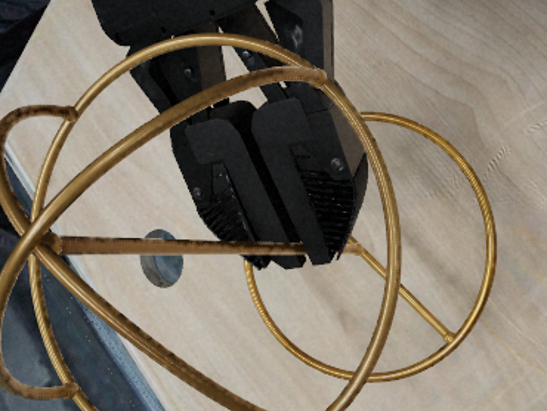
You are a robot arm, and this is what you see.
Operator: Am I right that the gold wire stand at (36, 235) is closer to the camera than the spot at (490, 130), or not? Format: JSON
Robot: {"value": true}
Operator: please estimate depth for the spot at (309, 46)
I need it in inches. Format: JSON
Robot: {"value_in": 11.4}
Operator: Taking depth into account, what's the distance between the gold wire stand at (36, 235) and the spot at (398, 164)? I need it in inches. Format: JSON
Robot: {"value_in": 12.0}
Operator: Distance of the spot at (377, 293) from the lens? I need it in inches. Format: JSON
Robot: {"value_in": 18.4}
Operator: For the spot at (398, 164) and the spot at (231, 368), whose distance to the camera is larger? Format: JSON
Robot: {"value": "spot at (231, 368)"}
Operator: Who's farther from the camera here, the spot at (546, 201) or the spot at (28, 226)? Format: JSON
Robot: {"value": "spot at (546, 201)"}
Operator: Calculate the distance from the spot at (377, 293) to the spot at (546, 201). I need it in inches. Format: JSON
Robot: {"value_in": 4.9}
